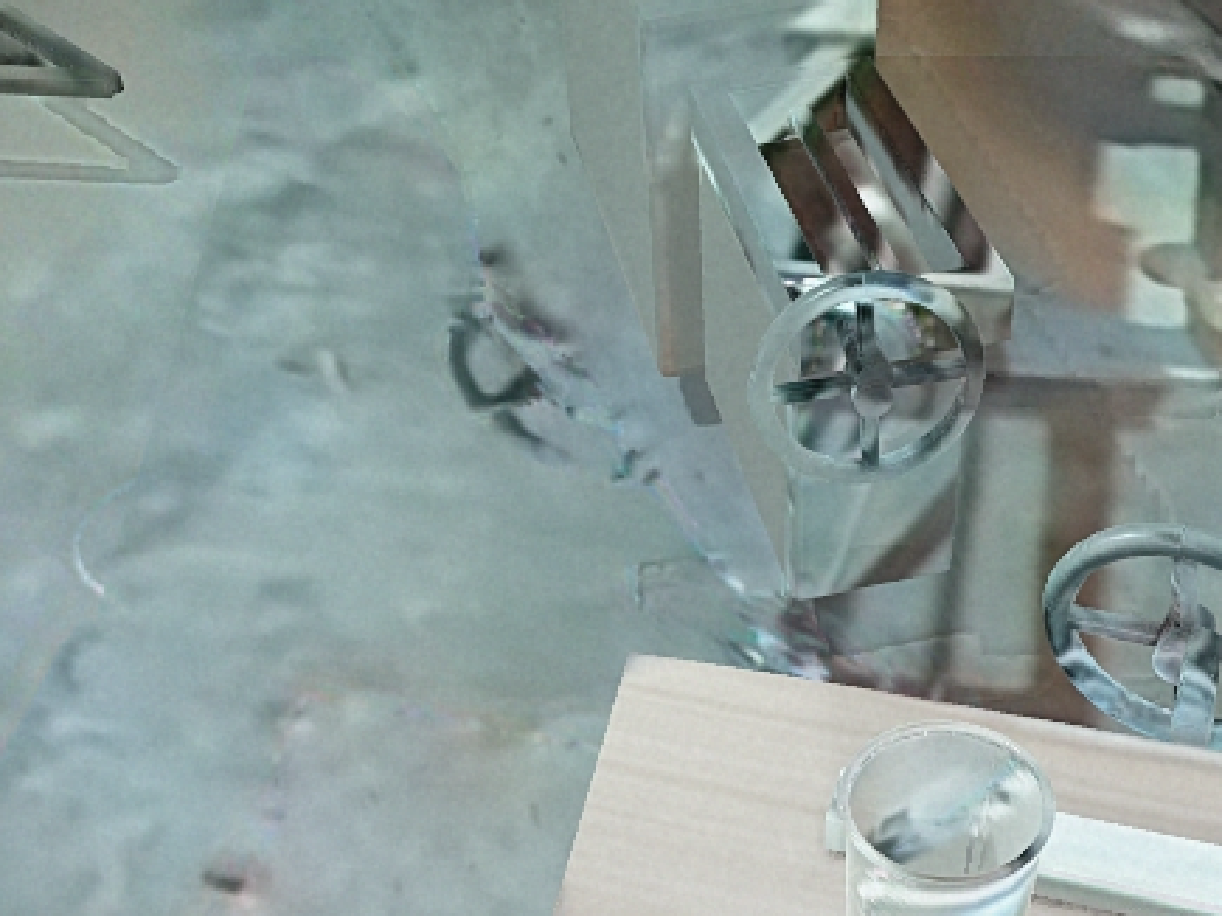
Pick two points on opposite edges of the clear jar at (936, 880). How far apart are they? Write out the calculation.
Real size ≈ 9.8 cm
Opposite edges: (845, 880), (1033, 880)
Apparent size = 1033 - 845 = 188 px
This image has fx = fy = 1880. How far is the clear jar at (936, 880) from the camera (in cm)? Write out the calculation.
Depth = focal length * real size / apparent size = 1880 * 9.8 / 188 = 98.0 cm
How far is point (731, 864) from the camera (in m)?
1.158
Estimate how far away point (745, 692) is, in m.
1.263
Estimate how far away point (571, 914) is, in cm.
113.8
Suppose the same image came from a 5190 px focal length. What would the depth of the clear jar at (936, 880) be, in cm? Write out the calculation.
Depth = focal length * real size / apparent size = 5190 * 9.8 / 188 = 270.5 cm
